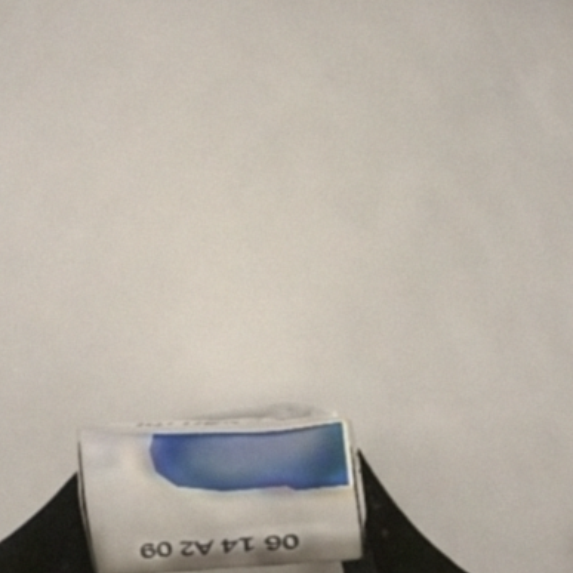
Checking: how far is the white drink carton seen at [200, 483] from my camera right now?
Approximately 105 mm
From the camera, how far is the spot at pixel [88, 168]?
Approximately 264 mm
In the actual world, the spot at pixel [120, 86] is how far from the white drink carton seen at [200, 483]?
Approximately 258 mm
